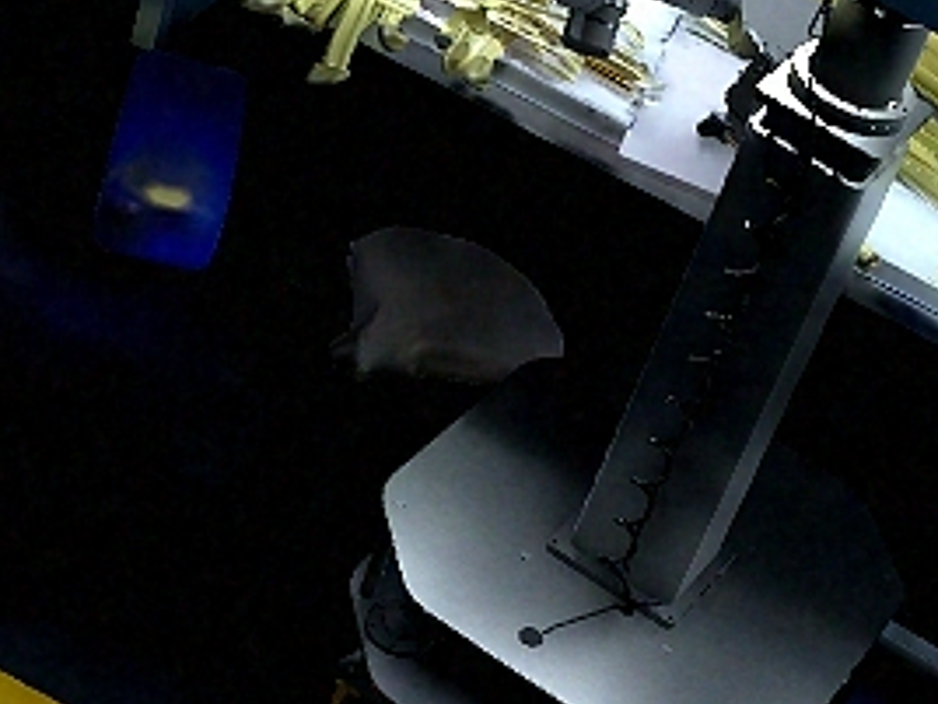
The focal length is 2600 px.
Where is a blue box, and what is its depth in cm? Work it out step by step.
Position in the image: (197, 152)
Edges: (112, 145), (234, 175)
Size in the image = √((234 − 112)² + (175 − 145)²) = 126 px
Real size ≈ 17.0 cm
Depth = focal length × real size ÷ size in the image = 2600 × 17.0 ÷ 126 = 350.8 cm
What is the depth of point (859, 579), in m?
3.163
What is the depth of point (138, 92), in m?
3.671
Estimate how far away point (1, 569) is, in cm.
325.9
